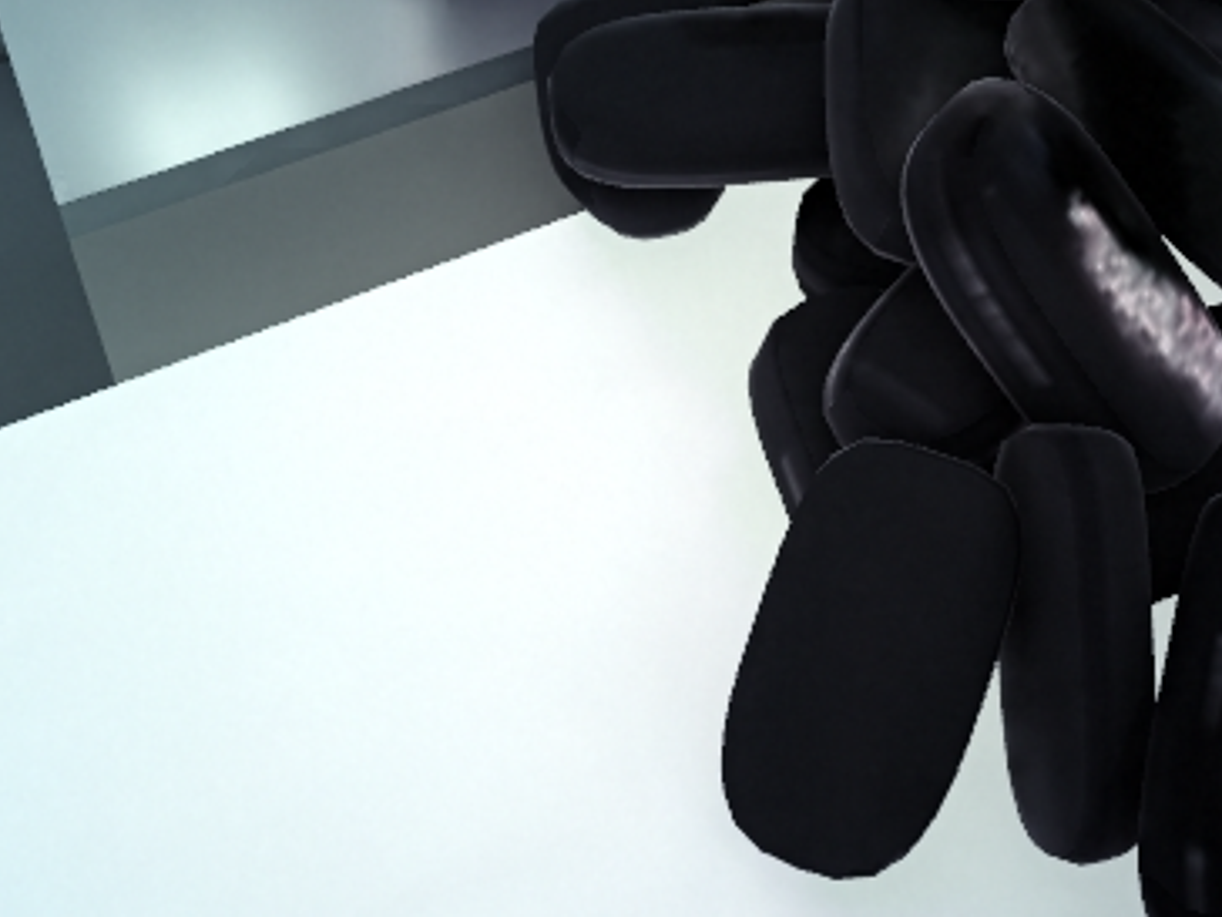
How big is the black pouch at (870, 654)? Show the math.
Physical size ≈ 14.4 cm
Opposite edges: (799, 869), (938, 454)
Apparent size = √((938 - 799)² + (869 - 454)²) = 438 px
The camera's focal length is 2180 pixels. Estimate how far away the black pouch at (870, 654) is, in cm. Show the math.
Distance from the camera = focal length · physical size / apparent size = 2180 · 14.4 / 438 = 71.7 cm
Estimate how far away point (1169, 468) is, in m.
0.75
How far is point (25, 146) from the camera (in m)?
1.93
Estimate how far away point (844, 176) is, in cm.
78.0
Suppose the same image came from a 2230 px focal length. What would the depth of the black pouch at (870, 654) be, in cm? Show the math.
Distance from the camera = focal length · physical size / apparent size = 2230 · 14.4 / 438 = 73.3 cm
